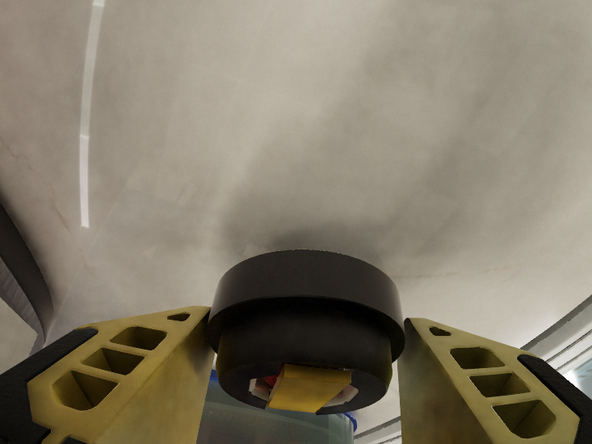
Measured from the camera, the farther of the point at (295, 207) and the point at (330, 266) is the point at (295, 207).
A straight line from the black stepped cylinder @ (258, 323) to the point at (43, 102) would be 8.2 cm long.
Between the point at (332, 333) and the point at (476, 219), the one closer to the camera is the point at (332, 333).
